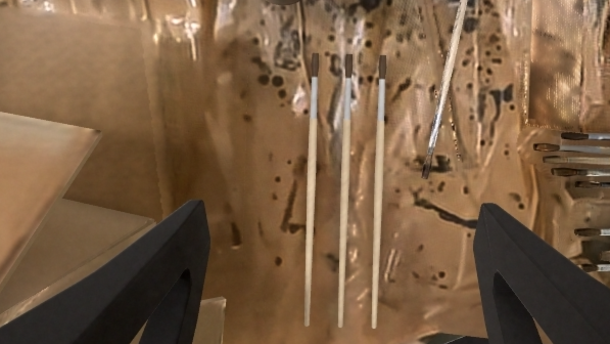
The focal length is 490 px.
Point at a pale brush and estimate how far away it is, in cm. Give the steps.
Location: (345, 124)
Edges: (340, 327), (348, 54)
Size in the image = √((348 - 340)² + (327 - 54)²) = 273 px
Physical size ≈ 17.7 cm
Distance from the camera = focal length · physical size / size in the image = 490 · 17.7 / 273 = 31.8 cm
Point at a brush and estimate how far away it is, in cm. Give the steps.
Location: (380, 177)
Edges: (373, 328), (383, 55)
Size in the image = √((383 - 373)² + (328 - 55)²) = 273 px
Physical size ≈ 17.7 cm
Distance from the camera = focal length · physical size / size in the image = 490 · 17.7 / 273 = 31.8 cm
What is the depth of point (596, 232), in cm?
31.6
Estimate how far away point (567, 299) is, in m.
0.070
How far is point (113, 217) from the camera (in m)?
0.305
